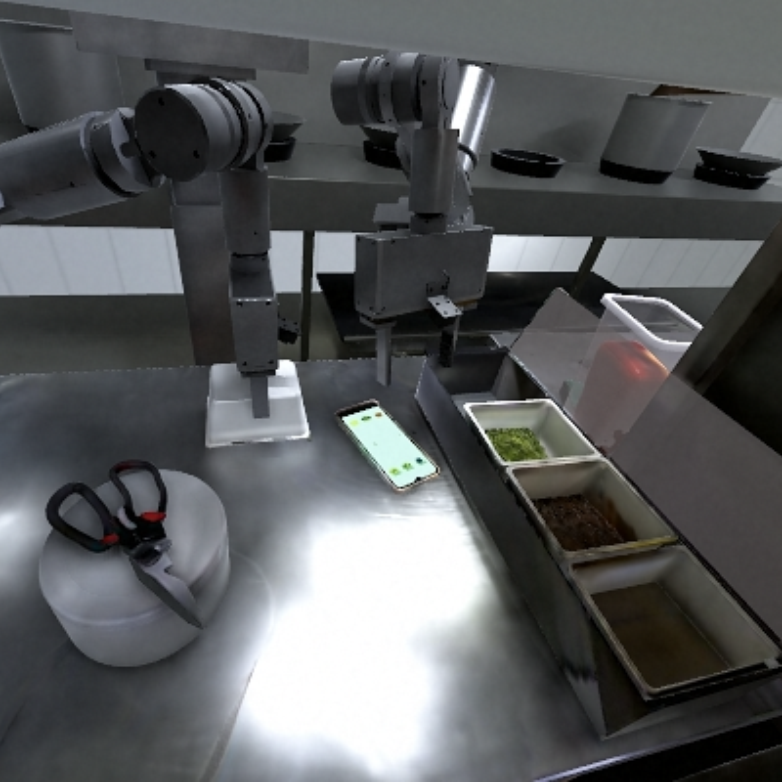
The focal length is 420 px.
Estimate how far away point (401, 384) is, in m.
0.71
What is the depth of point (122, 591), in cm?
32.7
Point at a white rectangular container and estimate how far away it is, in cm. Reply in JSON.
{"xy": [231, 405], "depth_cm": 51.6}
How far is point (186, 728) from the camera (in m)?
0.33
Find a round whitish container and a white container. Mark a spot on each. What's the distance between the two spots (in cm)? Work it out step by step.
Round whitish container: at (79, 569), depth ~ 33.7 cm
White container: at (589, 479), depth ~ 50.5 cm
Gap across the image ~ 51.0 cm
Depth gap = 50.5 - 33.7 = 16.8 cm
Straight-line distance = sqrt(gap across the image**2 + depth gap**2) = sqrt(51.0**2 + 16.8**2) = 53.7 cm
